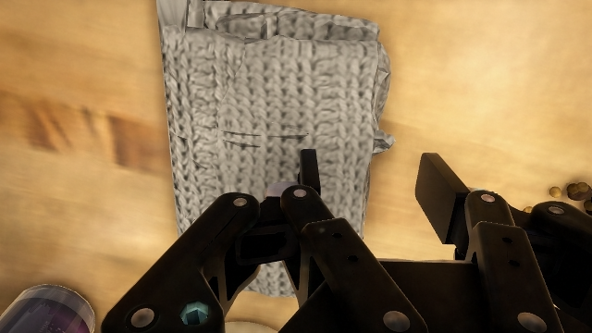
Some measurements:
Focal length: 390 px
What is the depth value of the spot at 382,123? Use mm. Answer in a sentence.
The spot at 382,123 sits 185 millimetres from the camera.
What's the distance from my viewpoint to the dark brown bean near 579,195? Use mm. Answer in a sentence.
The depth of the dark brown bean near 579,195 is 194 millimetres.
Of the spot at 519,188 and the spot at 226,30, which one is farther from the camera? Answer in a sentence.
Between the spot at 226,30 and the spot at 519,188, the one lying at greater depth is the spot at 519,188.
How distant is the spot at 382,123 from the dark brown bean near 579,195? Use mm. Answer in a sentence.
Between the dark brown bean near 579,195 and the spot at 382,123, the distance is 107 millimetres.
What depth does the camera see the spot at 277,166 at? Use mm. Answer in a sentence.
Looking through the camera, the spot at 277,166 is about 180 millimetres away.
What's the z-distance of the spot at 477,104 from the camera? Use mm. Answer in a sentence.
The camera is separated from the spot at 477,104 by 182 millimetres.
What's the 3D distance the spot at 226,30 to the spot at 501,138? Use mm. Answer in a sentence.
The spot at 226,30 and the spot at 501,138 are 138 millimetres apart.
